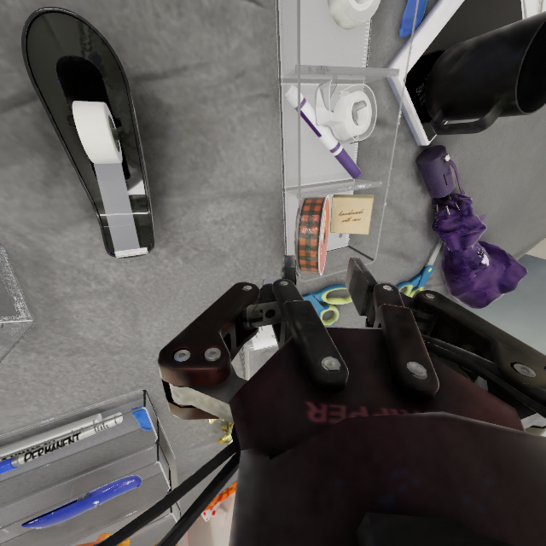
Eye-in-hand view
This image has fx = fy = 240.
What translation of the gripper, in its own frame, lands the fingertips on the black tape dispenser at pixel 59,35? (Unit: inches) The gripper should go 6.5 in left, 5.4 in up and 1.5 in forward.
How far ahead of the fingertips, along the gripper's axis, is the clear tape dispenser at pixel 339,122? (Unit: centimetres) 16.0 cm.
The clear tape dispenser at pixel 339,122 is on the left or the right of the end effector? Right, no doubt.
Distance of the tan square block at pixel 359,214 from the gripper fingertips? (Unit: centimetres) It measures 19.0 cm.
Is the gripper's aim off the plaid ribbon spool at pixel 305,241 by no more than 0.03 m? yep
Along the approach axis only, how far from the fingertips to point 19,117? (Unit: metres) Roughly 0.066 m ahead of the tips.
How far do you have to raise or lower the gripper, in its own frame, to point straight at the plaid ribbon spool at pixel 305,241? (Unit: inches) Move the gripper 0.5 in down.
